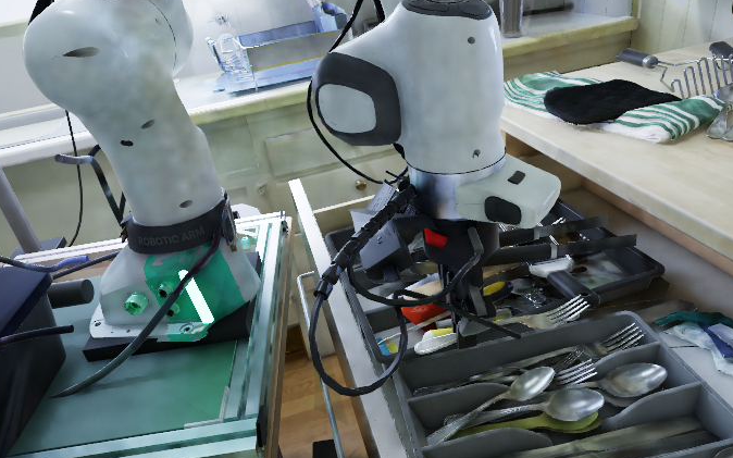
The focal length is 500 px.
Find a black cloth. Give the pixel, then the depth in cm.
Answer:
(605,97), 80.8 cm

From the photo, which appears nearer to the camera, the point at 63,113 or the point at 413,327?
the point at 413,327

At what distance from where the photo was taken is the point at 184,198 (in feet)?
1.870

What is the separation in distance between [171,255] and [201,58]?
4.240 ft

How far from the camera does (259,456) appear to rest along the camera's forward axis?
19.99 inches

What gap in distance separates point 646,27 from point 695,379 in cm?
123.2

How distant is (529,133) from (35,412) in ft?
2.484

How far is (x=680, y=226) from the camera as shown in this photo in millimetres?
544

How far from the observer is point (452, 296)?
515 millimetres

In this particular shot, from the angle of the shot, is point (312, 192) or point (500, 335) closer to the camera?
point (500, 335)

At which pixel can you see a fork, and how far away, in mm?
(535, 323), 572 mm

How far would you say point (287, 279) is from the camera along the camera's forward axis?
2.655 feet

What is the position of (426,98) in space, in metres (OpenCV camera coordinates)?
(0.047, -0.102, 0.393)

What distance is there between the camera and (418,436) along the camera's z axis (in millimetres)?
520

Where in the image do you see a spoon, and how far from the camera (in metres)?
(566, 408), 0.541 metres

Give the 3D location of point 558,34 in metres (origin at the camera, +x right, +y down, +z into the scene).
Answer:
(0.531, -0.540, 1.402)

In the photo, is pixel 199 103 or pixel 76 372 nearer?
pixel 76 372

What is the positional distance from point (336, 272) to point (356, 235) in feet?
0.135

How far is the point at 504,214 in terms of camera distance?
419 mm

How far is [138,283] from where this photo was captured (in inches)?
23.82
